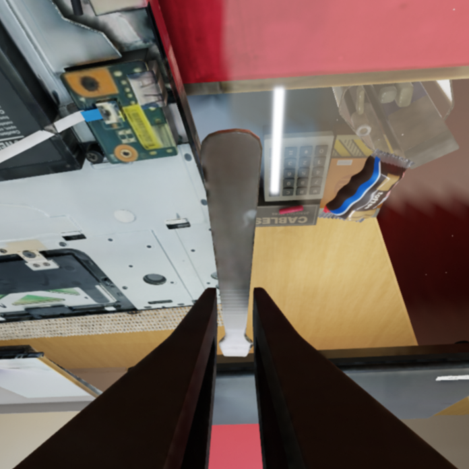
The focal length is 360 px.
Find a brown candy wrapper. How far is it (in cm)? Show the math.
Location: (382, 170)
Endpoints: (341, 219), (397, 155)
Apparent size = √((397 - 341)² + (219 - 155)²) = 85 px
Physical size ≈ 3.8 cm
Distance = focal length · physical size / apparent size = 360 · 3.8 / 85 = 16.1 cm
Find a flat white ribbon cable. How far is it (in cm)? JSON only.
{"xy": [27, 140], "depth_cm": 12.1}
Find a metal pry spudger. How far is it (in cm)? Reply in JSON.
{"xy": [233, 178], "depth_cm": 6.7}
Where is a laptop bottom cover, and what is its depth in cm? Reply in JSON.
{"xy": [42, 389], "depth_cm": 44.9}
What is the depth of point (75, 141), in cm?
13.0
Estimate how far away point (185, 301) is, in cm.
24.8
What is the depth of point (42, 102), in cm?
11.3
